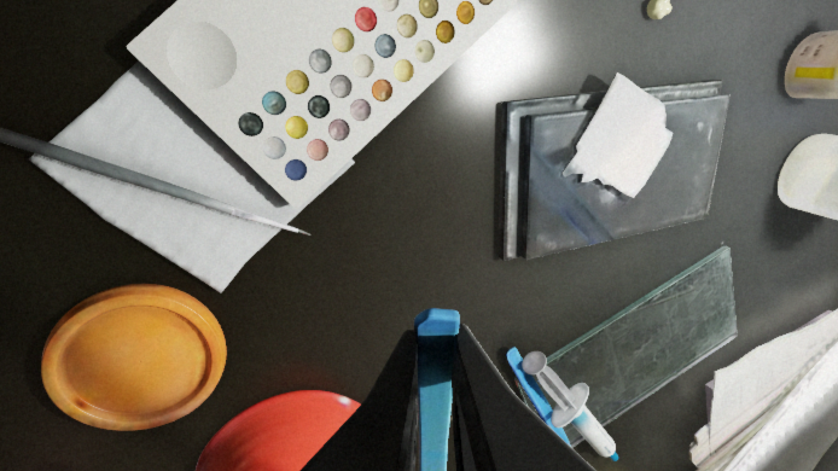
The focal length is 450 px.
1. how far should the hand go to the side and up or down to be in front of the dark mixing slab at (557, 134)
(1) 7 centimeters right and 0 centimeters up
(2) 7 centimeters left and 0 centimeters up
(1)
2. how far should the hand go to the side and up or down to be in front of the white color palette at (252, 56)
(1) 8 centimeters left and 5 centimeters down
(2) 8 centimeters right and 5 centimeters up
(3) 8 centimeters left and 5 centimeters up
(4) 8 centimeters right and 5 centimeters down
(3)
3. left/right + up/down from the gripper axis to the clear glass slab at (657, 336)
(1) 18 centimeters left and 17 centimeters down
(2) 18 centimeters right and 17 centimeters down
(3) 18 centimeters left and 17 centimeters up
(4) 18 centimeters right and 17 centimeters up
(2)
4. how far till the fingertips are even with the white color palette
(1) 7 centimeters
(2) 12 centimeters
(2)
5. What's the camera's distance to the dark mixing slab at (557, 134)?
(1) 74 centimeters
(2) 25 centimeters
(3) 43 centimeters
(2)
